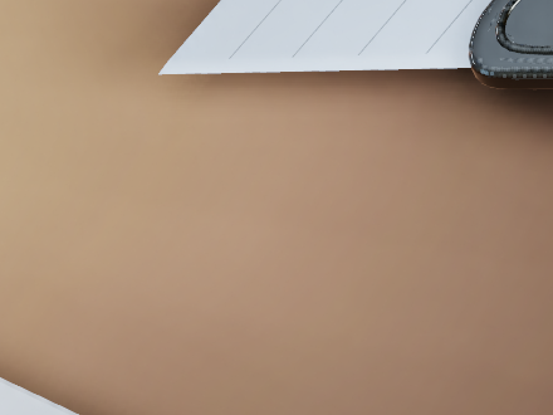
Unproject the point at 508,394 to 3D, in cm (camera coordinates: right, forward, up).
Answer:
(3.1, 23.5, -2.5)

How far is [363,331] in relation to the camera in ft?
0.81

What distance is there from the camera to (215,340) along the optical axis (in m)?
0.26

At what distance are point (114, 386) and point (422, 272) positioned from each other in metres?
0.05

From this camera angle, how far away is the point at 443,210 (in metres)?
0.25

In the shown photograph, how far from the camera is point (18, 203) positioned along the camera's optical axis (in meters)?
0.28

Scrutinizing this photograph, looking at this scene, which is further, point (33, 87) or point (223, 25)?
point (33, 87)

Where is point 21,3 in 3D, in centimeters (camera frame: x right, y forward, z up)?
(-4.5, 30.6, 3.6)

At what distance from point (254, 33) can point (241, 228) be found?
1.20 inches

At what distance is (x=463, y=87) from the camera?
0.26m

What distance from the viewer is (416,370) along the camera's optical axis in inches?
9.51

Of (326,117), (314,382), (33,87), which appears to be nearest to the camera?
(314,382)

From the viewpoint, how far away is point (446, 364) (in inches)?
9.46

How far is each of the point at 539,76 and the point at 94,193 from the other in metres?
0.08

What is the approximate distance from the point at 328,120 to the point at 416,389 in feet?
0.16

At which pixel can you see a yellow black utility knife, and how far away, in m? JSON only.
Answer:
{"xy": [513, 19], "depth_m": 0.249}

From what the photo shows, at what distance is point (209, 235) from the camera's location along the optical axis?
0.872 feet

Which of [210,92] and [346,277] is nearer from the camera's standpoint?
[346,277]
